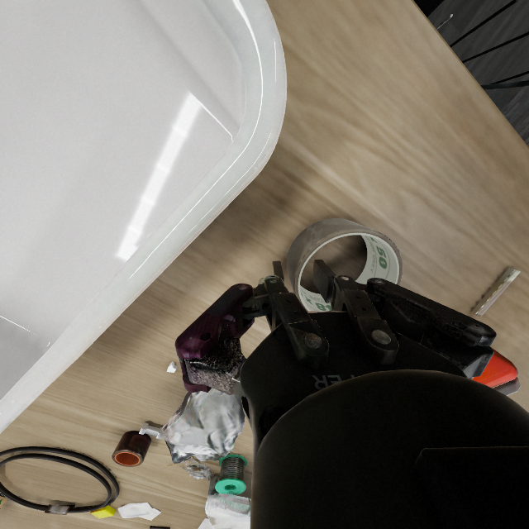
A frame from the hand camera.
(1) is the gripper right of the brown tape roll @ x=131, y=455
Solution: Yes
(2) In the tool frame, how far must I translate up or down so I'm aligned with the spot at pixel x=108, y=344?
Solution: Down 10.4 centimetres
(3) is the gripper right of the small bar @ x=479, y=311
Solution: No
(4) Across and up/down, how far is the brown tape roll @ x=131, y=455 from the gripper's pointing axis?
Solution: Left 23.0 centimetres, down 31.0 centimetres
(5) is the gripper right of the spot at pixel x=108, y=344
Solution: Yes
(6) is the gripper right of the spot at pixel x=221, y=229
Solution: Yes
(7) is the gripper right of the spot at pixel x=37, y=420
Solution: Yes
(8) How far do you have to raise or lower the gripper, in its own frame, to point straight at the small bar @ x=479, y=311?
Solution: Down 6.0 centimetres
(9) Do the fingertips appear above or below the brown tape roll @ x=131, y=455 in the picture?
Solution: Above
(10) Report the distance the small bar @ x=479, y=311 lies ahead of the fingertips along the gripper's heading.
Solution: 1.7 centimetres
